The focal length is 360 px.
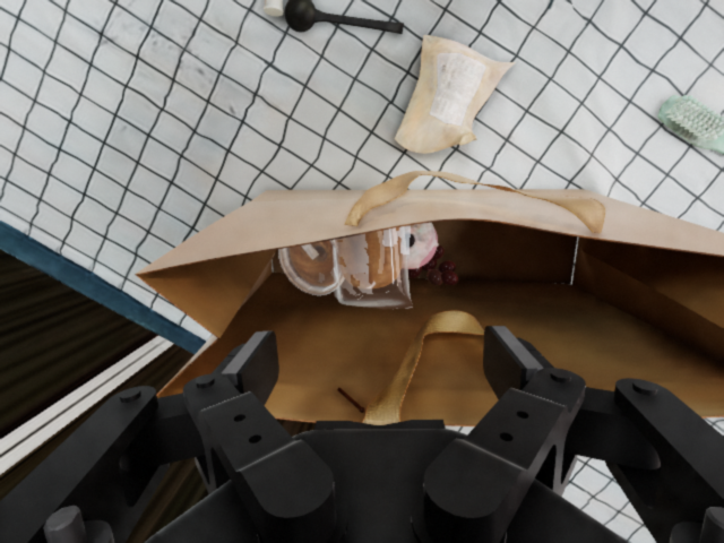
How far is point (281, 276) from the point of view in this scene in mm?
471

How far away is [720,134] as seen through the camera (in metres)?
0.40

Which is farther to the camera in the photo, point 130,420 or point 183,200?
point 183,200

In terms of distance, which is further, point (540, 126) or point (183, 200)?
point (183, 200)

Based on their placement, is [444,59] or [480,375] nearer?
[480,375]

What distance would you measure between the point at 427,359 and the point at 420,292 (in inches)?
5.53

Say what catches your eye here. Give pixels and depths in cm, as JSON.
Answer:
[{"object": "black spoon", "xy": [302, 18], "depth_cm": 40.1}, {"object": "green brush", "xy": [697, 126], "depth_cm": 40.0}]

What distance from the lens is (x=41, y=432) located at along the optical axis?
1.879 feet

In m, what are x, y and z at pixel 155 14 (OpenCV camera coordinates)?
(-0.243, -0.302, 0.418)

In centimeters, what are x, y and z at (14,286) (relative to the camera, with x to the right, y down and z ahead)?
(-75.8, 3.3, 77.6)

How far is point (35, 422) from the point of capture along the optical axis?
0.59 meters

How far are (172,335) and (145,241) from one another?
0.14 metres

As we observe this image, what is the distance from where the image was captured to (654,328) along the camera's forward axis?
0.33 metres

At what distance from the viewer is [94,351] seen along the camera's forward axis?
78.4 cm

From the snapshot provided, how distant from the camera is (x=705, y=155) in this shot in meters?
0.42

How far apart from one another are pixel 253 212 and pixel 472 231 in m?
0.27

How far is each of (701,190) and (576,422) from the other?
51.5 cm

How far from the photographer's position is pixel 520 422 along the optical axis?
2.90 inches
